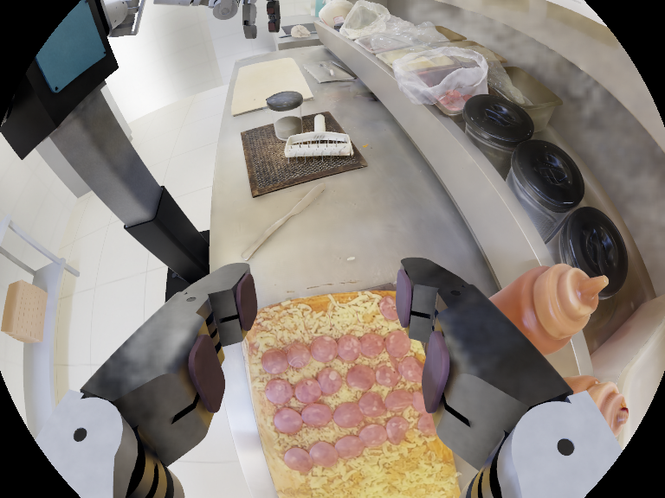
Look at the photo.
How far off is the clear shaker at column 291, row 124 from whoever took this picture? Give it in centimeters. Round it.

Approximately 48 centimeters

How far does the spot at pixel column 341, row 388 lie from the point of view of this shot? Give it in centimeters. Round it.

Approximately 28 centimeters

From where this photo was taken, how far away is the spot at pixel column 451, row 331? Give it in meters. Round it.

Approximately 0.07 meters

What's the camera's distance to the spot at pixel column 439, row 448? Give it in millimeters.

Approximately 230 millimeters

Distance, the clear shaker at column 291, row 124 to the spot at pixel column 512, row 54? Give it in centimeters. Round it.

Approximately 63 centimeters

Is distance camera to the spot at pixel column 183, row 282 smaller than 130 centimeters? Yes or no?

Yes

